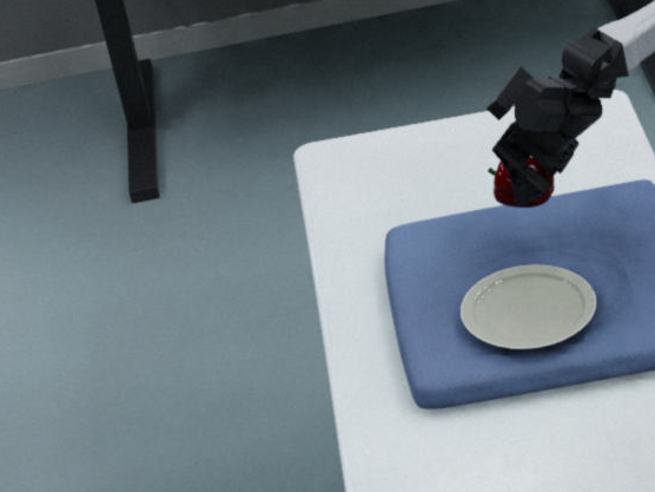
Prompt: What's the as-the-crow-flies distance from the surface at (x=318, y=389) to the plate @ (x=513, y=319)? Tell me briefly.
Response: My estimate is 1.23 meters.

Prompt: Which is farther away in this picture, the plate @ (x=513, y=319) or the surface at (x=156, y=235)? Tell me briefly.
Response: The surface at (x=156, y=235), I'd say.

Prompt: Find the depth of the surface at (x=126, y=269). Tell me briefly.
Response: Its depth is about 4.36 meters.

Prompt: Range to the surface at (x=536, y=345)? Tell me briefly.
Response: I'd say 2.65 meters.

Prompt: Quick one: depth of the surface at (x=265, y=292)? Tell me briefly.
Response: Around 4.21 meters.

Prompt: How far does the camera sit from the surface at (x=134, y=268)? Tell me briefly.
Response: Around 4.36 meters.

